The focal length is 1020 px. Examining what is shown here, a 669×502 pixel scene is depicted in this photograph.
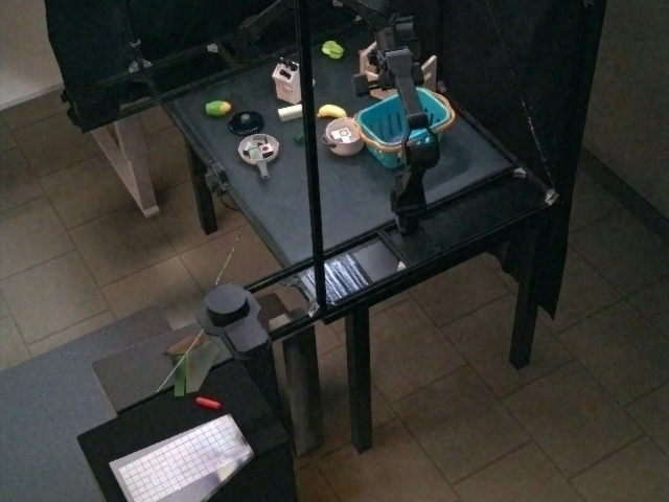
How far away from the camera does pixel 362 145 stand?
3.003m

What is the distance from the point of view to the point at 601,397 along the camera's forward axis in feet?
10.804

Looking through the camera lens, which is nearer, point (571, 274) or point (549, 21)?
point (549, 21)

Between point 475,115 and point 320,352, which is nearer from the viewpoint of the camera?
point 475,115

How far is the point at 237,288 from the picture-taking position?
2563 mm

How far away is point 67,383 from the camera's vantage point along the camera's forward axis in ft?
11.213

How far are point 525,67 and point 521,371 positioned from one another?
1105 millimetres

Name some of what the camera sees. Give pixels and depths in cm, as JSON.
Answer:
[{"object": "white rectangular slab", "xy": [148, 471], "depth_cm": 257.6}, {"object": "black round lid", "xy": [248, 124], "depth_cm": 309.4}, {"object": "blue basket", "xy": [362, 123], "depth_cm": 290.3}, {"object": "frying pan", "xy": [257, 162], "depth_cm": 295.8}]

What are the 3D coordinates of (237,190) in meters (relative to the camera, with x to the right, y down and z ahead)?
(-0.276, -0.172, 2.919)

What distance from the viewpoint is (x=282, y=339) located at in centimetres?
276.3

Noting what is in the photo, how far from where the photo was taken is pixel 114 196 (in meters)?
4.034

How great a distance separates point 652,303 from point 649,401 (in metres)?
0.414

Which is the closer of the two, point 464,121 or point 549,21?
point 549,21

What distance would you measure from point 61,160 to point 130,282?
0.778 m

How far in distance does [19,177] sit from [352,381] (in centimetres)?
191.6

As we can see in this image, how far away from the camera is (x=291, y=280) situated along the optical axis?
2676 millimetres

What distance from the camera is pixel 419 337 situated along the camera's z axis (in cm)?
349.2

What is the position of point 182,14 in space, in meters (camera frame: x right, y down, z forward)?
(-0.489, -0.761, 3.282)
